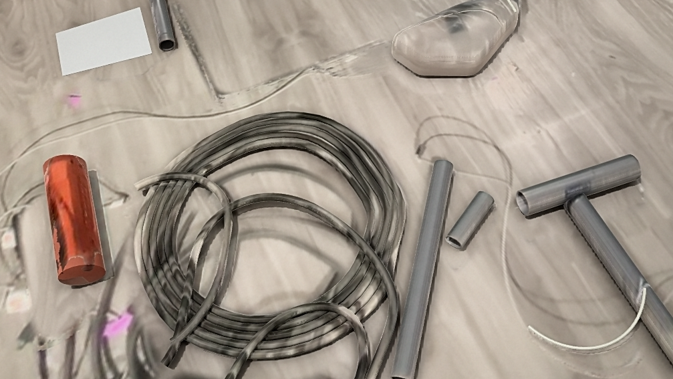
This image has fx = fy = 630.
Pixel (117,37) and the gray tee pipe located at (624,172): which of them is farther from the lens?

Pixel (117,37).

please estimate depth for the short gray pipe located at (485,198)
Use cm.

79.0 cm.

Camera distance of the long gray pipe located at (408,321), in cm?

71.9 cm.

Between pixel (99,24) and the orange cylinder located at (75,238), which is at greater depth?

Pixel (99,24).

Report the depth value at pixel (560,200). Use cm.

78.3 cm.

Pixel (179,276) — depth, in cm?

77.0 cm.

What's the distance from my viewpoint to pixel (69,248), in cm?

74.9 cm.

